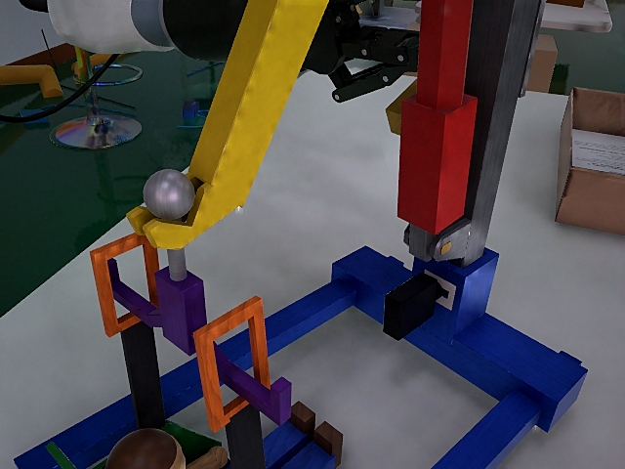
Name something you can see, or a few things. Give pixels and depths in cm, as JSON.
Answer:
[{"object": "key", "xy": [405, 314], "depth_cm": 28.1}, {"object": "boom", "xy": [249, 102], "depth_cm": 15.8}, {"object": "ram", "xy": [437, 124], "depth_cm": 22.7}, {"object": "brown cardboard box", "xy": [600, 212], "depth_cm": 48.4}]

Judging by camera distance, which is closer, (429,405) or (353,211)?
(429,405)

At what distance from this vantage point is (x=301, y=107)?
28.82 inches

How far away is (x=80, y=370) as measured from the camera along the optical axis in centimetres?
33.9

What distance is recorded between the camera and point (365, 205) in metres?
0.520

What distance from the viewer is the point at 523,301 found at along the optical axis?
1.338 feet

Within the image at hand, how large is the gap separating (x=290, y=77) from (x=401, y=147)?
0.307ft

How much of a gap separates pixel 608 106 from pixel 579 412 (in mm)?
458

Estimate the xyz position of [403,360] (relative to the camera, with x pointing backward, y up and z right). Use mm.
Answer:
(-355, -78, 56)

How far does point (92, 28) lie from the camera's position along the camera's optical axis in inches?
20.24

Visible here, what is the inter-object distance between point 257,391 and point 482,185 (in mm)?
158

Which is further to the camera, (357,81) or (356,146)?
(356,146)

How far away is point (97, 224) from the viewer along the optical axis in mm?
1904

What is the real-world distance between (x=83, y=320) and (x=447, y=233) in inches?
9.69

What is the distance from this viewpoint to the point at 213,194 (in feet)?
0.533

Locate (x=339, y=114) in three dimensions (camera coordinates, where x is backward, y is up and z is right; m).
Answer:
(-0.715, 0.149, 0.033)

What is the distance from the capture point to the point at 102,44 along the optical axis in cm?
52.3

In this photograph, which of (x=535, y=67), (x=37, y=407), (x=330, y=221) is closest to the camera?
(x=37, y=407)
